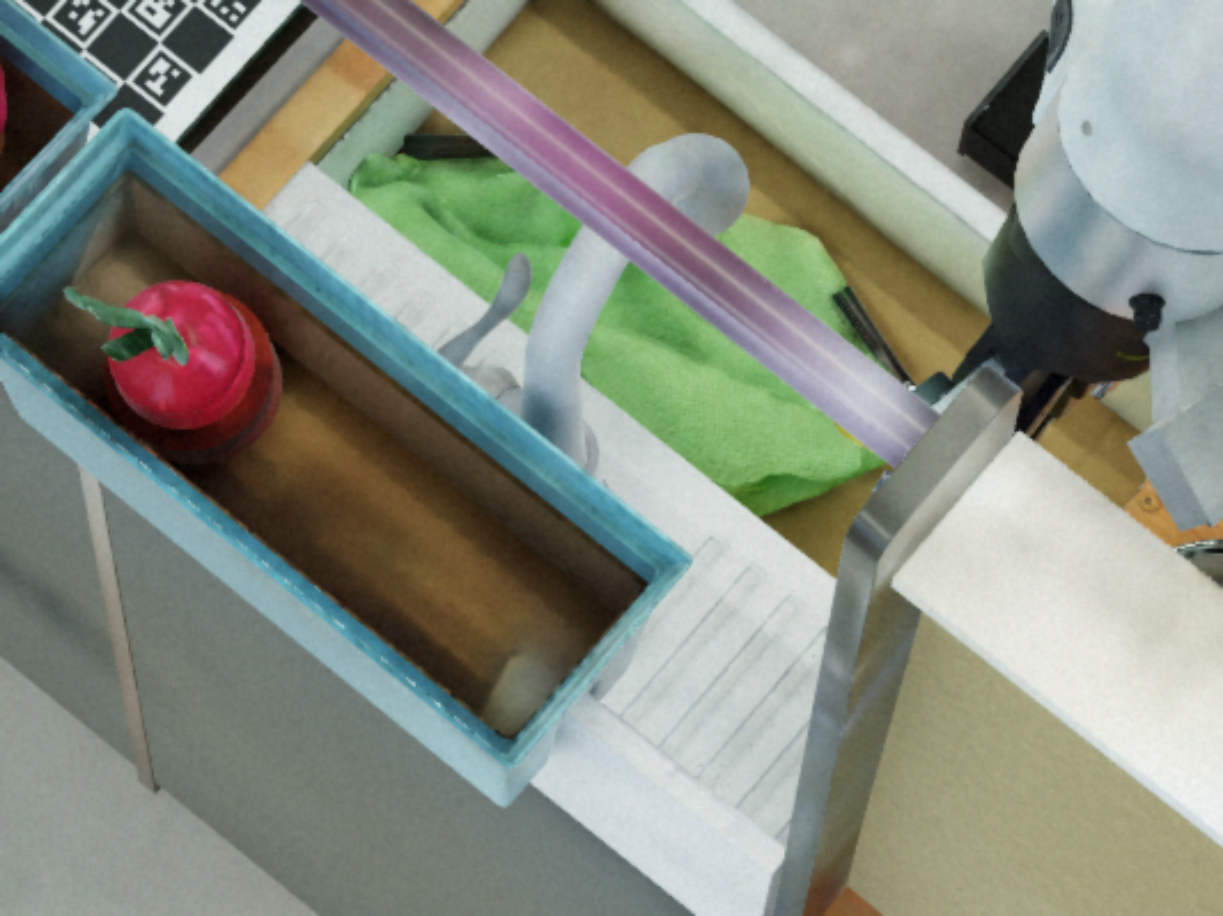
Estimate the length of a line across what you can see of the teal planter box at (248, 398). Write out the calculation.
True span: about 26.8 cm
Endpoints: (21, 215), (608, 690)
Span in the image = sqrt((608 - 21)^2 + (690 - 215)^2) = 755 px
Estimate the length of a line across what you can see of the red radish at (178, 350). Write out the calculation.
True span: about 5.2 cm
Endpoints: (144, 289), (218, 420)
Span in the image = sqrt((218 - 144)^2 + (420 - 289)^2) = 150 px
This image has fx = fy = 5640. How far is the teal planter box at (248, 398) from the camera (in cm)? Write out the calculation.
Distance = focal length * true span / span in the image = 5640 * 26.8 / 755 = 200.2 cm
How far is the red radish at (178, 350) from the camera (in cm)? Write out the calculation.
Distance = focal length * true span / span in the image = 5640 * 5.2 / 150 = 195.5 cm
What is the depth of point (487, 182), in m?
2.232
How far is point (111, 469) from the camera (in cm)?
200.9
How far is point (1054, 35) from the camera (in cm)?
193.1
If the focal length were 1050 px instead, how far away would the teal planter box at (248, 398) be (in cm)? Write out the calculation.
Distance = focal length * true span / span in the image = 1050 * 26.8 / 755 = 37.3 cm
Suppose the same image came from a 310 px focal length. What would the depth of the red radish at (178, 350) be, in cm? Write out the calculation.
Distance = focal length * true span / span in the image = 310 * 5.2 / 150 = 10.7 cm
